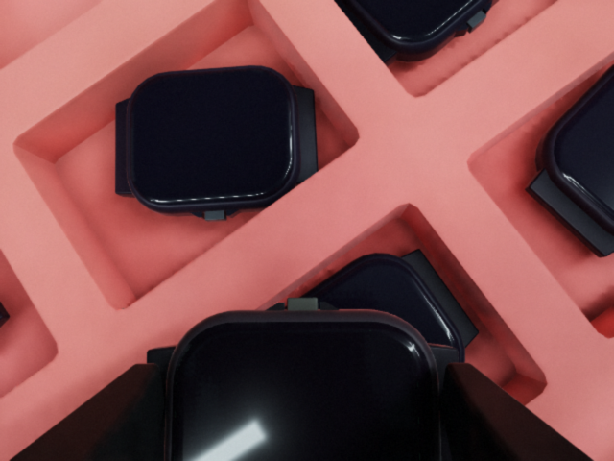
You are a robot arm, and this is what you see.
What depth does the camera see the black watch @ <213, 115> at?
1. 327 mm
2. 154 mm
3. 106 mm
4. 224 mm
2
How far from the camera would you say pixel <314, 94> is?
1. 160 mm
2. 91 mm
1
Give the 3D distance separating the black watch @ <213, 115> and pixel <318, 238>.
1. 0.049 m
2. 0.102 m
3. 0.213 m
1
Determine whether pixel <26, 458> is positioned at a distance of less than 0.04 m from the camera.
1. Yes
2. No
2
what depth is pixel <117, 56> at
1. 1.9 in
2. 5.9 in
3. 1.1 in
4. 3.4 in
2
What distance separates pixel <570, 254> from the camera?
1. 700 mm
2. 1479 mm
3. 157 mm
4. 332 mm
3
